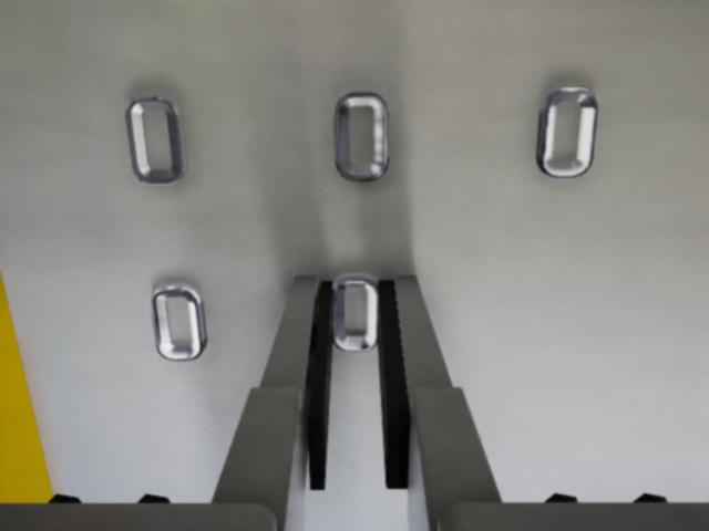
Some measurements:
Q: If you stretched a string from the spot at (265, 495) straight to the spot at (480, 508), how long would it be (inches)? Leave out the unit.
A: 1.0
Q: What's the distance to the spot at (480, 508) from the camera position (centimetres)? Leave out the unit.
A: 6.6
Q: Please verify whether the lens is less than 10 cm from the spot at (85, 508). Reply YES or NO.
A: YES.
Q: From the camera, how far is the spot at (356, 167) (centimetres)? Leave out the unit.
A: 13.2
